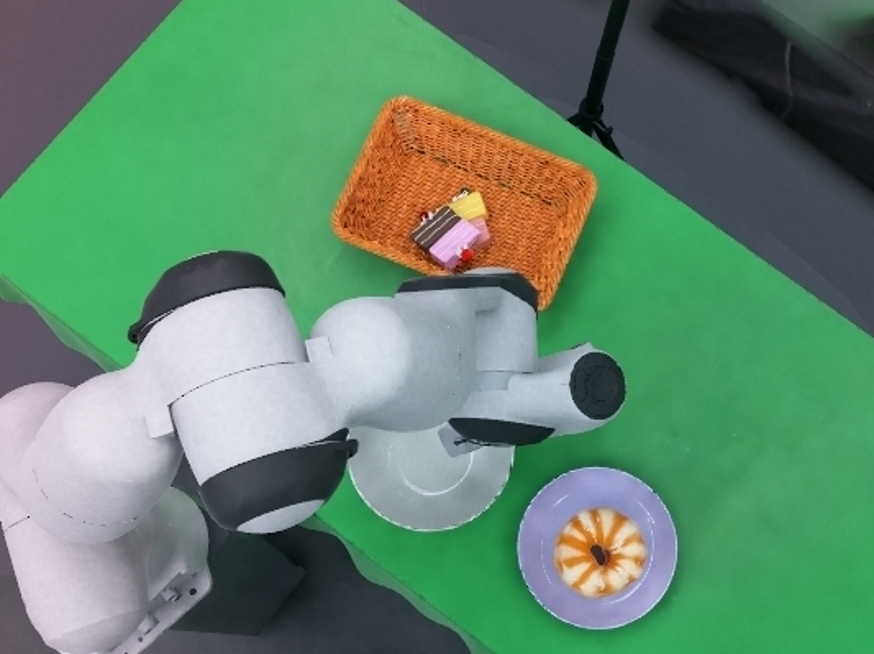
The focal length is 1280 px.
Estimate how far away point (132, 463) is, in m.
0.944
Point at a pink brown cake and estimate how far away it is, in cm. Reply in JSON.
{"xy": [443, 233], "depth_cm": 168.8}
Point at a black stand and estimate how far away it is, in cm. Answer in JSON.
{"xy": [619, 7], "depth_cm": 179.3}
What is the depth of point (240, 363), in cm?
93.1
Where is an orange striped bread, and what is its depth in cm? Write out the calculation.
Location: (571, 543)
Opposite edges: (554, 559), (645, 545)
Size in pixels = sqrt((645 - 554)^2 + (559 - 545)^2) = 92 px
Physical size: about 11.2 cm
Depth = focal length * physical size / size in pixels = 1280 * 11.2 / 92 = 155.8 cm
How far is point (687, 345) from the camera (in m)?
1.712
